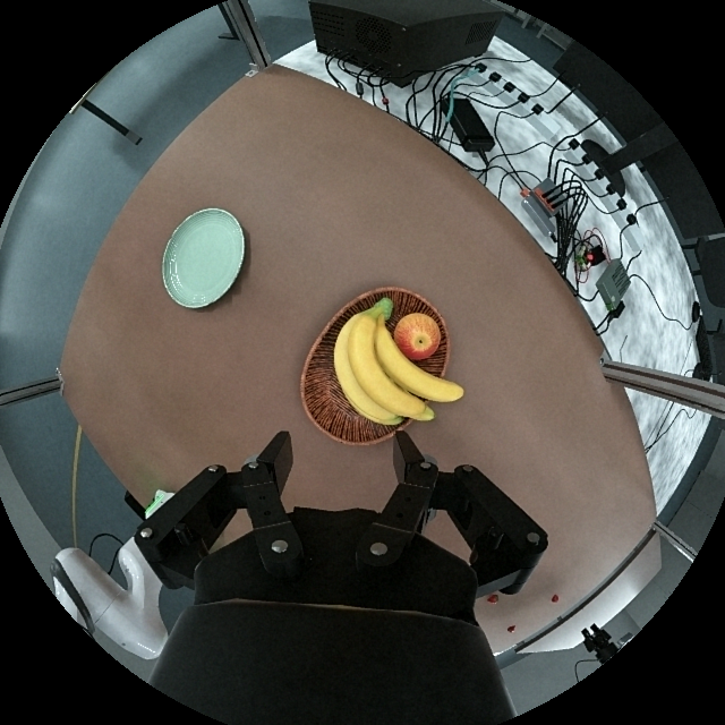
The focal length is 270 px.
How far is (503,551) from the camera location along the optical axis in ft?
0.210

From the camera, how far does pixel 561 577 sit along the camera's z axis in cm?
57.2

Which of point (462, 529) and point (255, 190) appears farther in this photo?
point (255, 190)

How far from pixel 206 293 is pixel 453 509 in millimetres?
519

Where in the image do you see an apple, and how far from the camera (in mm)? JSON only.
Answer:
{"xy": [421, 332], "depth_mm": 381}

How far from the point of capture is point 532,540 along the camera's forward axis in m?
0.057

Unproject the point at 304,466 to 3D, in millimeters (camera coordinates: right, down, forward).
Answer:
(-116, 205, 492)

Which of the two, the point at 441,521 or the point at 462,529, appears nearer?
the point at 462,529

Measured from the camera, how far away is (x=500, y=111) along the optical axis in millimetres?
379

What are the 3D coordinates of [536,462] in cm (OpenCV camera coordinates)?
(40.1, 23.1, 49.3)

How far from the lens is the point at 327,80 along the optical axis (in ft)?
1.238

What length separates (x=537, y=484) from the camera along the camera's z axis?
502 mm

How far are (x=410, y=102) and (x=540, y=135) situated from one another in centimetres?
34.5

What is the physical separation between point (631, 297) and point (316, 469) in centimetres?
90.9

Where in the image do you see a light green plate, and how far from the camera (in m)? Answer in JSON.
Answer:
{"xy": [219, 256], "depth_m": 0.432}

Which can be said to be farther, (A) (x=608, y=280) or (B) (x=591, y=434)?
(B) (x=591, y=434)

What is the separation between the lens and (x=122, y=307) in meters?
0.449

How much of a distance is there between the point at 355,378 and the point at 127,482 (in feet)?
2.554

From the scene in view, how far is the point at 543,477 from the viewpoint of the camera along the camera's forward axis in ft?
1.637
